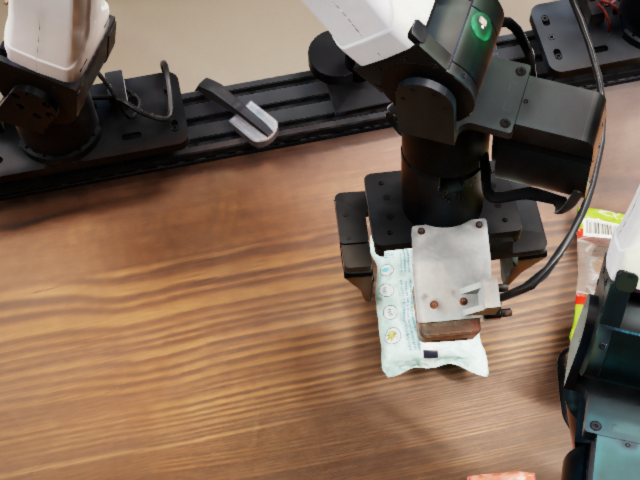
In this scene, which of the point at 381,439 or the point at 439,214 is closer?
the point at 439,214

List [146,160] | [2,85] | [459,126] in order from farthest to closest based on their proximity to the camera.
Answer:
1. [146,160]
2. [2,85]
3. [459,126]

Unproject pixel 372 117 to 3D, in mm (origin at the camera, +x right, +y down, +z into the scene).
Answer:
(44, -102, 1023)

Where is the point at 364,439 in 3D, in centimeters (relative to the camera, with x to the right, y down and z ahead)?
(3.3, 14.9, 92.1)

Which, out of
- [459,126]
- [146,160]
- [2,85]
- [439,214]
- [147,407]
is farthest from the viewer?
[146,160]

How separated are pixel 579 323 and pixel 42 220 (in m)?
0.484

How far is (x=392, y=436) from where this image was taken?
92.1 centimetres

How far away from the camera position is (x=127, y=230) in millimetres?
999

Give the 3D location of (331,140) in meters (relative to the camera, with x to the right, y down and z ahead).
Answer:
(0.010, -0.084, 1.036)

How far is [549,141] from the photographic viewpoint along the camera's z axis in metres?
0.739

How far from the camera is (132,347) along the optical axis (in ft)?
3.132

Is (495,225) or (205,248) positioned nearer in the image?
(495,225)

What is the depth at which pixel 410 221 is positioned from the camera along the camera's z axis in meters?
0.844

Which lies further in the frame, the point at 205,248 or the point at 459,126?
the point at 205,248

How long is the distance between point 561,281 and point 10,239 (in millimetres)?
444

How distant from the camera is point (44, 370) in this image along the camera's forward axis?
3.106 ft

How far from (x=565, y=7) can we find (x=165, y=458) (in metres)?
0.498

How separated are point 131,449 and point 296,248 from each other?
20.6 cm

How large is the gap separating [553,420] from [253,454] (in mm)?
227

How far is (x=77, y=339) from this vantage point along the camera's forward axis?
95.8cm

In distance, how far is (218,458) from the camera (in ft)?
3.002

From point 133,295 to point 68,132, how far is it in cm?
13.7

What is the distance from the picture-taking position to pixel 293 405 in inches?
36.73
